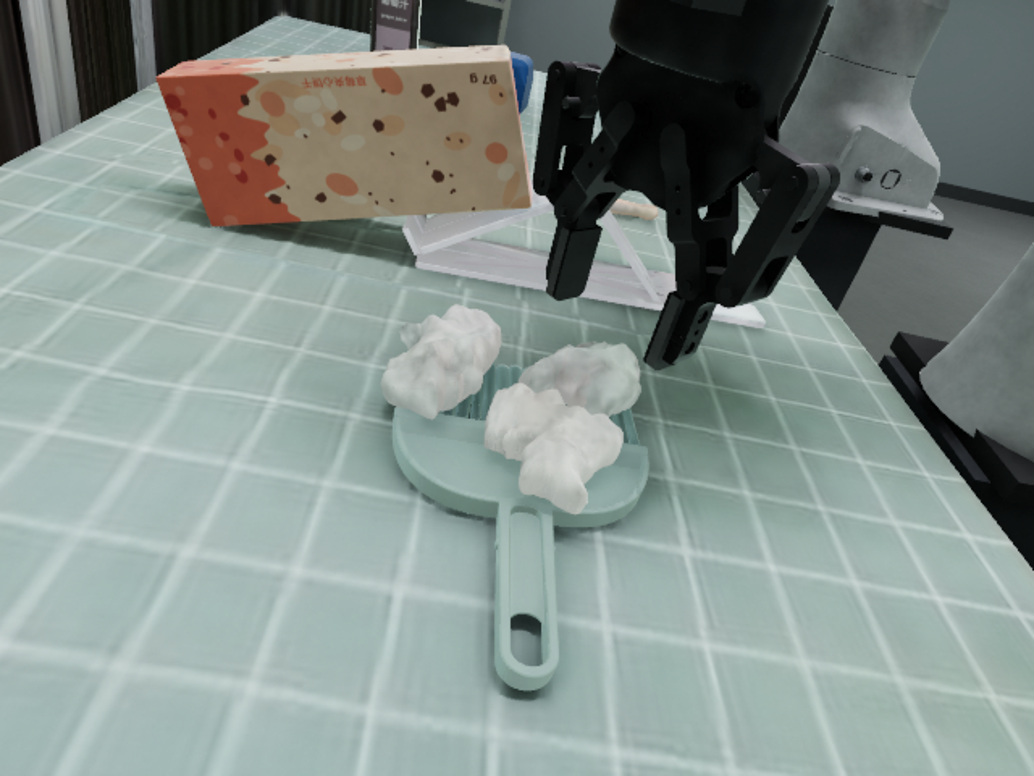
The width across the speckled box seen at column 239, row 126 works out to ninety-seven millimetres.
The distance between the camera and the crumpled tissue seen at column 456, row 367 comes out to three hundred thirty-eight millimetres.
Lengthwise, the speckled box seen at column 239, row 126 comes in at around two hundred seven millimetres.
